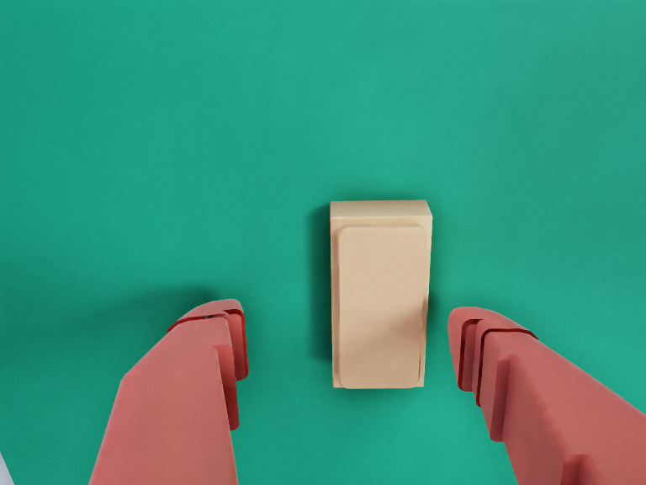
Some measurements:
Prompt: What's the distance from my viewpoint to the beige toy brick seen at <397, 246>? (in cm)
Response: 9.7 centimeters

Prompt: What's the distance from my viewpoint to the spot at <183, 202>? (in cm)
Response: 10.5 centimeters

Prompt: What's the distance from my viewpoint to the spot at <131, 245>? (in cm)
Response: 10.8 centimeters

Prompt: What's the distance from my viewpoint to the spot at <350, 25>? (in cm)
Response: 9.4 centimeters

